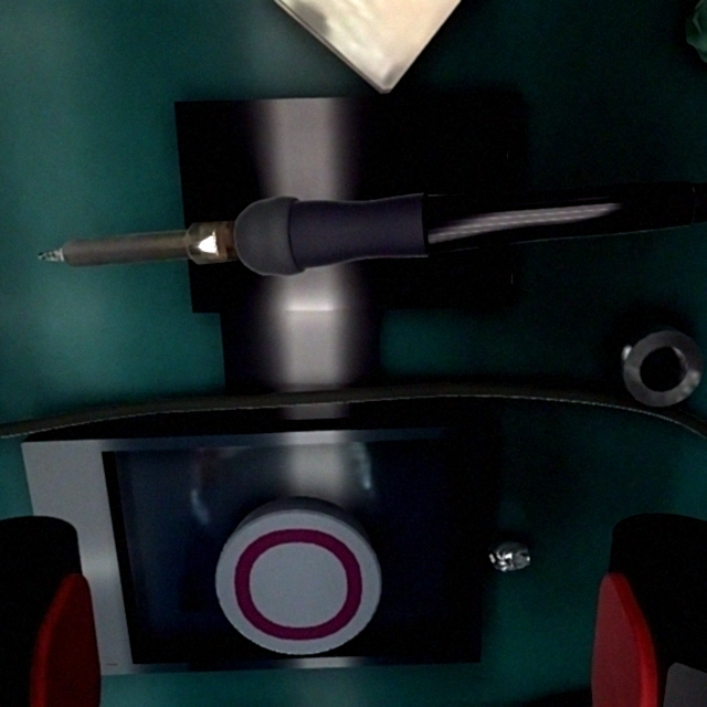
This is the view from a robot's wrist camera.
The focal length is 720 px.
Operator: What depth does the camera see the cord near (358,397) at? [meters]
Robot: 0.275m.
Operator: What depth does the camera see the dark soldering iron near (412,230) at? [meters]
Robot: 0.189m.
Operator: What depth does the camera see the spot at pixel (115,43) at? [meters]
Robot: 0.250m.
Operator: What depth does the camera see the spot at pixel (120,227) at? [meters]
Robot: 0.268m.
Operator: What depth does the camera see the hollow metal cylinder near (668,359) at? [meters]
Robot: 0.279m.
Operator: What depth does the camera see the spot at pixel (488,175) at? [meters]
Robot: 0.188m.
